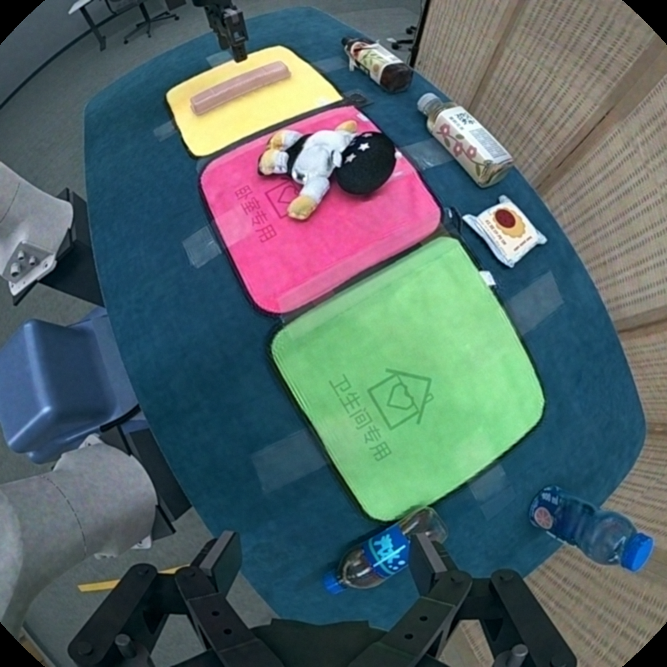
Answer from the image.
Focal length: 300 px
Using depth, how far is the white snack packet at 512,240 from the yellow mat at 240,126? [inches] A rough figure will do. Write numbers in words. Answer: Eighteen inches.
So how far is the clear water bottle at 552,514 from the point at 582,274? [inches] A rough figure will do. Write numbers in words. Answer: Fifteen inches.
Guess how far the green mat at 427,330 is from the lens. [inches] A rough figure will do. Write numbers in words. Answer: Fourteen inches.
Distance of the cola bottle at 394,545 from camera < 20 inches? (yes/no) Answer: Yes.
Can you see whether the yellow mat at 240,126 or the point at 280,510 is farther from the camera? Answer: The yellow mat at 240,126.
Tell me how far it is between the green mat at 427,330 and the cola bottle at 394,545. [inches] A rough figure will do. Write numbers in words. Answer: Ten inches.
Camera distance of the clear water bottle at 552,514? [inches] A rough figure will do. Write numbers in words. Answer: Eleven inches.
